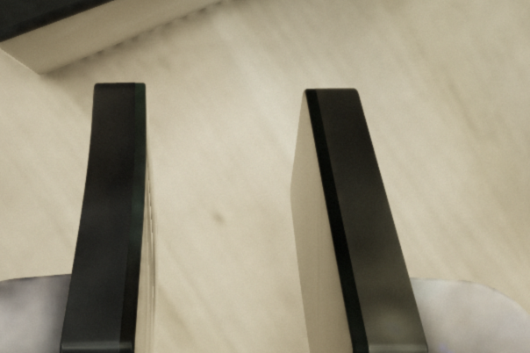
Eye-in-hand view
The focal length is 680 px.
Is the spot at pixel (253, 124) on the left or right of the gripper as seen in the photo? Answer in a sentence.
Aligning the TCP with the spot at pixel (253, 124) requires a shift to the right.

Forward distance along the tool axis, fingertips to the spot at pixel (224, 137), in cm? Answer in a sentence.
Counting only the direction the gripper points, the spot at pixel (224, 137) is ahead of the jaw tips by 6.9 cm.

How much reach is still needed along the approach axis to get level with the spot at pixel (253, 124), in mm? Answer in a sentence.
The forward distance from the fingertips along the tool axis to the spot at pixel (253, 124) is 71 mm.

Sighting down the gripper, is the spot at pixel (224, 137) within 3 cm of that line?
No

